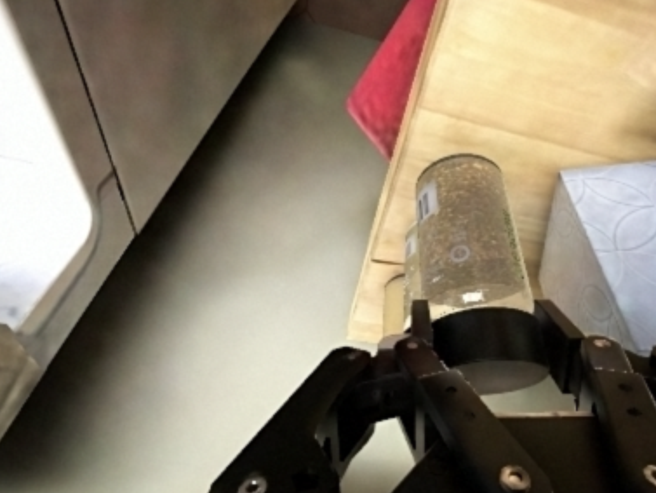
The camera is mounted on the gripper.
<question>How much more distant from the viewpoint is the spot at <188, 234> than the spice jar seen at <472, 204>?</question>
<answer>34.9 cm</answer>
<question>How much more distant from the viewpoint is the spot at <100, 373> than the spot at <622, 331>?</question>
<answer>23.4 cm</answer>
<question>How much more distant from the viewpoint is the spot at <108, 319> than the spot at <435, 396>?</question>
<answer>34.1 cm</answer>
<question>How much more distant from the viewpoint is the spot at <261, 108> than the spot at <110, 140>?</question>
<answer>40.0 cm</answer>
